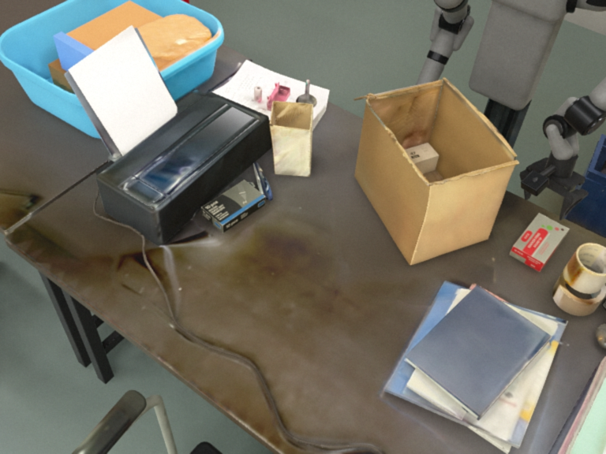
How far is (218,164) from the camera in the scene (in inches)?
60.29

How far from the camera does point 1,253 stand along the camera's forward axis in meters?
2.421

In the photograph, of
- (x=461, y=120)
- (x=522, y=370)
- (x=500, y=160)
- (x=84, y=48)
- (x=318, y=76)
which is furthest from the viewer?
(x=318, y=76)

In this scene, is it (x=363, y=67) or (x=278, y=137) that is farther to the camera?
(x=363, y=67)

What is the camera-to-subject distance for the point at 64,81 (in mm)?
1805

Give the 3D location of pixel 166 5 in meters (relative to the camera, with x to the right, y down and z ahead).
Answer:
(-0.408, -0.660, 1.936)

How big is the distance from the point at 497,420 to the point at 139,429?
1204 millimetres

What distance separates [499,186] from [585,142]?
5.991 feet

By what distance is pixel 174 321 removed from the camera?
1359 millimetres

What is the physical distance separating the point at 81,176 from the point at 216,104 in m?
0.385

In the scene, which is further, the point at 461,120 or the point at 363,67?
the point at 363,67

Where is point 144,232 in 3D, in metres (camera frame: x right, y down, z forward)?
(-0.364, 0.014, 1.487)

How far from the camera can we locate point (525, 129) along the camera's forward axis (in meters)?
3.019

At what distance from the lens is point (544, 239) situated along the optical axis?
151.7cm

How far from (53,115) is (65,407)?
91.2cm

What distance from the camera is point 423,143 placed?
5.517 feet

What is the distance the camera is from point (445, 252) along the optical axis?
4.968 ft

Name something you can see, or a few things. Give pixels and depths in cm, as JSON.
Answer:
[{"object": "small open-topped container", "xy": [286, 151], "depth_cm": 160.5}, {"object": "small rectangular box", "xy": [243, 201], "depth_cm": 156.0}, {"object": "brown cardboard box", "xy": [408, 202], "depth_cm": 141.0}, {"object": "navy blue notebook", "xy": [465, 366], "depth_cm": 126.5}, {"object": "black printer", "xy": [180, 166], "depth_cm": 149.1}]
